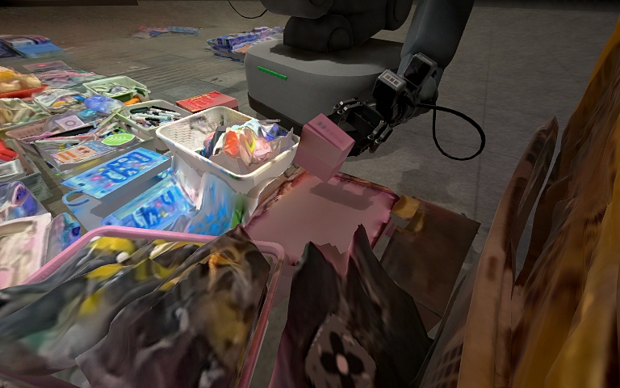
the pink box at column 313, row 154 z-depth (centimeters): 33.3
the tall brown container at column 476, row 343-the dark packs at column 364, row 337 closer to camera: tall brown container
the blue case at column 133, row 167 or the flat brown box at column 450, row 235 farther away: blue case
